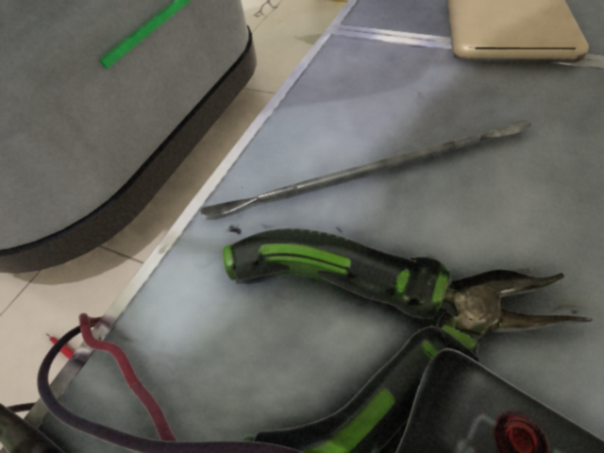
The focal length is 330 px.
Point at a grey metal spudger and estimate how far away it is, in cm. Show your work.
Position in the image: (463, 141)
Edges: (201, 213), (531, 123)
Apparent span = sqrt((531 - 201)^2 + (213 - 123)^2) = 342 px
True span: about 16.3 cm
Depth = focal length * true span / apparent span = 330 * 16.3 / 342 = 15.7 cm
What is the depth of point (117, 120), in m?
0.37
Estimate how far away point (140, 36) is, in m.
0.36
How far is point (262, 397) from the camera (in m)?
0.11
